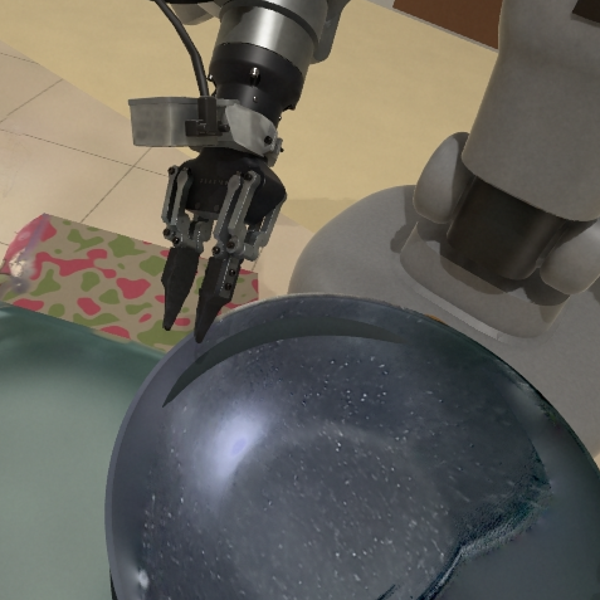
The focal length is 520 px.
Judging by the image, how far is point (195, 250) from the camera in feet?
1.28

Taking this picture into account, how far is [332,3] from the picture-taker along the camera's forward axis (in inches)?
16.25

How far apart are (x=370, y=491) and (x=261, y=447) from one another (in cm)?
9.3

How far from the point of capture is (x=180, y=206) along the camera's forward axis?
374mm

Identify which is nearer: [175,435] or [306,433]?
[175,435]

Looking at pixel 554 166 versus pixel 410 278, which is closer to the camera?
pixel 554 166

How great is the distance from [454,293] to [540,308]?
0.370 feet

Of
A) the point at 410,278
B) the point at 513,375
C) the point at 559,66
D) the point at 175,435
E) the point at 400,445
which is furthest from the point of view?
the point at 410,278

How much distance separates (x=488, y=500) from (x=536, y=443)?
0.186 feet

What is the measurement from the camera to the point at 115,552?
278mm

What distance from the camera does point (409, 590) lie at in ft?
1.21

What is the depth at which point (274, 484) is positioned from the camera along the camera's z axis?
1.325 ft

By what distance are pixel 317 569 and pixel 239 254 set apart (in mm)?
226

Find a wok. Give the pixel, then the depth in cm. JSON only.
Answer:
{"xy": [247, 336], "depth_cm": 42.3}

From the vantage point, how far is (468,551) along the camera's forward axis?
0.39 m

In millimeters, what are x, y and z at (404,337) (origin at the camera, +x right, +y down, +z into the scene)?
(90, 33, 459)

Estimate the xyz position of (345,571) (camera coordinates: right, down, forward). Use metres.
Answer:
(0.031, 0.192, 0.368)

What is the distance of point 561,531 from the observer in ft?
1.22
